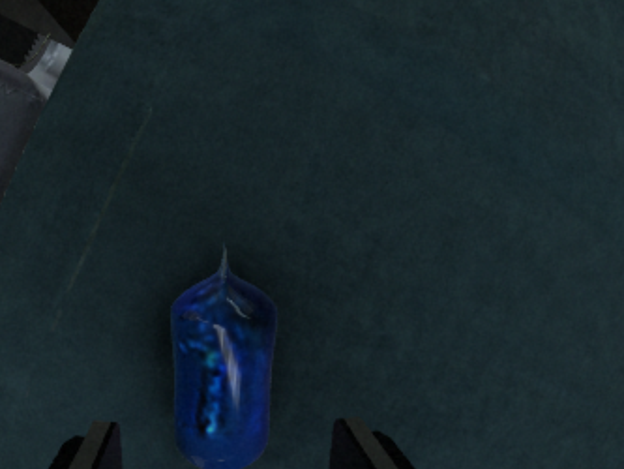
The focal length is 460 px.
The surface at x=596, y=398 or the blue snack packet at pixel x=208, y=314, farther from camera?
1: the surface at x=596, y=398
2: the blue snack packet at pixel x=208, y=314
1
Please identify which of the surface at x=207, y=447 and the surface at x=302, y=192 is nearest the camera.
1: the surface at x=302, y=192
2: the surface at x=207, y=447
2
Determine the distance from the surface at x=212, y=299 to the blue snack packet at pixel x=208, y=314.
6 millimeters
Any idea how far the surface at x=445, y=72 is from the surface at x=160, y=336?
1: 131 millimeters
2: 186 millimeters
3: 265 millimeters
2
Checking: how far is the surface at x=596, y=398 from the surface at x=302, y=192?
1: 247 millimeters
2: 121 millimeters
1
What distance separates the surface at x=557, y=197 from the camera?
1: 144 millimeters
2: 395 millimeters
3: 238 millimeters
3
